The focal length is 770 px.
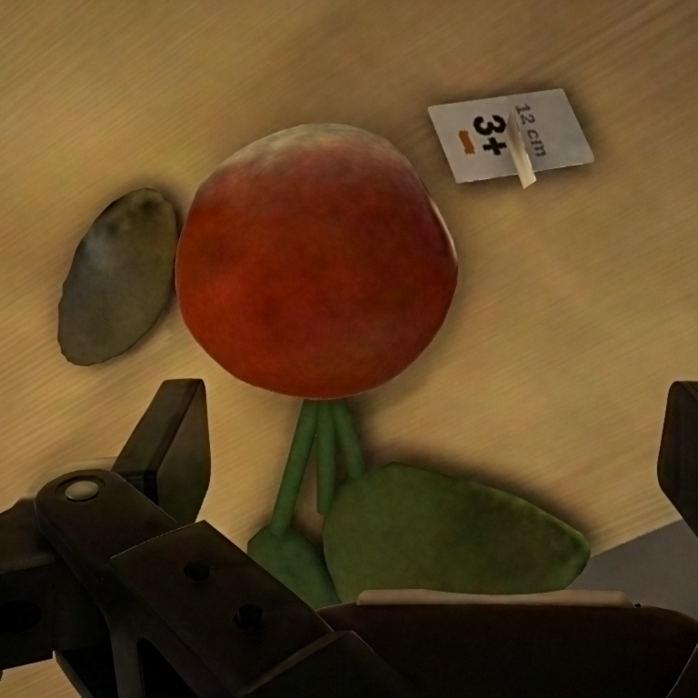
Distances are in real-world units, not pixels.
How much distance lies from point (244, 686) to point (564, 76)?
0.739ft

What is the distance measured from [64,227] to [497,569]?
0.20 m

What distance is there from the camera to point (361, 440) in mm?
273

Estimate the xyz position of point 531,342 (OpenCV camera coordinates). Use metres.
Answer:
(0.060, -0.002, 0.254)

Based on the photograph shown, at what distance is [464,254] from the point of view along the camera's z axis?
256mm

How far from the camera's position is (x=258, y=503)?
285 mm

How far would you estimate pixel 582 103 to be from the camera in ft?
0.79

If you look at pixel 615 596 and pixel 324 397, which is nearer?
pixel 615 596

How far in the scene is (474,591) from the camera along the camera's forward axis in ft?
0.84

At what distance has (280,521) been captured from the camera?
27.2 centimetres

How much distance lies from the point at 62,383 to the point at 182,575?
24.5cm

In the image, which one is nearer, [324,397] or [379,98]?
[324,397]

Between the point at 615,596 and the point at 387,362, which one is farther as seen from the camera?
the point at 387,362

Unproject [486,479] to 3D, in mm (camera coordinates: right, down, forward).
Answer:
(47, 45, 264)

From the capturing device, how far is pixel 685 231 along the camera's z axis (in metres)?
0.24

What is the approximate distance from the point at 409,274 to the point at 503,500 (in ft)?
0.31

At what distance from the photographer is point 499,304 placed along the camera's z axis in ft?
0.84
